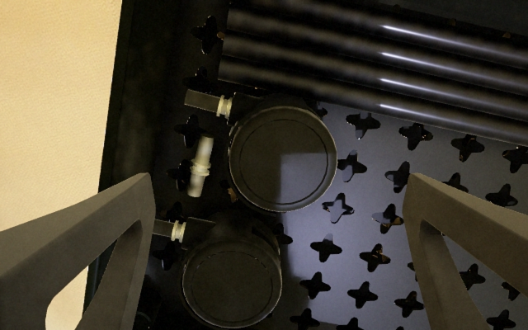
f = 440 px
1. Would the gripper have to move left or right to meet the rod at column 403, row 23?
To center on the rod at column 403, row 23, the arm must translate right.
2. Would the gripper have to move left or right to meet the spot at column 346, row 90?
To center on the spot at column 346, row 90, the arm must translate right.
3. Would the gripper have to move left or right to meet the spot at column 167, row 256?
To center on the spot at column 167, row 256, the arm must translate left.
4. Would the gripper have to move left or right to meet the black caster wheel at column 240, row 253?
To center on the black caster wheel at column 240, row 253, the arm must translate left.
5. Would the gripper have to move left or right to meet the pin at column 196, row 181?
To center on the pin at column 196, row 181, the arm must translate left.
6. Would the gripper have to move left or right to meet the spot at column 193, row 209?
To center on the spot at column 193, row 209, the arm must translate left.
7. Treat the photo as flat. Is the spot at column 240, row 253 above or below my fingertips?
In the photo, the spot at column 240, row 253 is below the fingertips.
